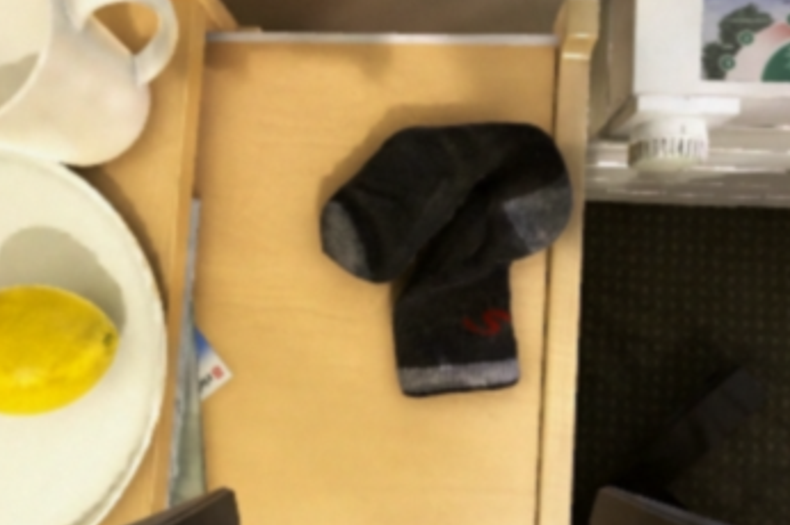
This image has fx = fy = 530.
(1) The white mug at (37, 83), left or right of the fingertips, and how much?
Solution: Left: 15.8 cm.
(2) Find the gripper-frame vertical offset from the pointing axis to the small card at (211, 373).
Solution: Down: 13.3 cm.
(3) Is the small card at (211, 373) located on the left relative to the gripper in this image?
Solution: Yes.
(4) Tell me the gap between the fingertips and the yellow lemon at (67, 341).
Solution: 22.8 cm.
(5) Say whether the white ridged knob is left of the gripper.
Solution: No.
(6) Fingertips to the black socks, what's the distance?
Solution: 20.0 cm.
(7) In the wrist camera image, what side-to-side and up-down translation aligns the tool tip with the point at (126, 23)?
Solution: Left: 17.1 cm, then up: 7.1 cm.
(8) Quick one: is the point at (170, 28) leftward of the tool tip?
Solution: Yes.
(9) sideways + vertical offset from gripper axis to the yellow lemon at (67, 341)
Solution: Left: 16.7 cm, then down: 6.4 cm.
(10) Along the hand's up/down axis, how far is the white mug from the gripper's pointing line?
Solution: Up: 5.7 cm.
